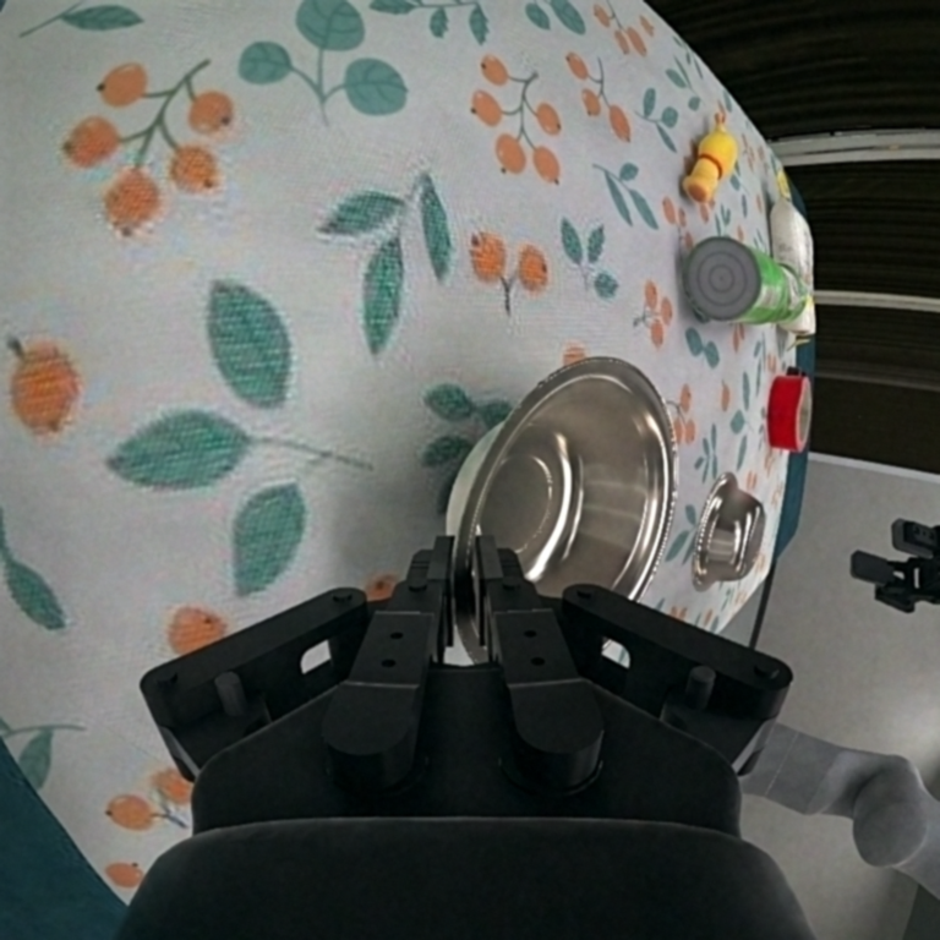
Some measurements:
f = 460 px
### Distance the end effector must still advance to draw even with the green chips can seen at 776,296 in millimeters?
Looks like 176 millimetres.

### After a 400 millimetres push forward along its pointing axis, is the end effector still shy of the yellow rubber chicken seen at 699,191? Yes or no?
no

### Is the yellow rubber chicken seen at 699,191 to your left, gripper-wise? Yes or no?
no

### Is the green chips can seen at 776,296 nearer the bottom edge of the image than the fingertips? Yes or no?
No.

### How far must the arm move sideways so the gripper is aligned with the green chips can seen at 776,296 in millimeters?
I'd say 251 millimetres to the right.

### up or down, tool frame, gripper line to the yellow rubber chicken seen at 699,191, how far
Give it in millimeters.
220 millimetres up in the tool frame.

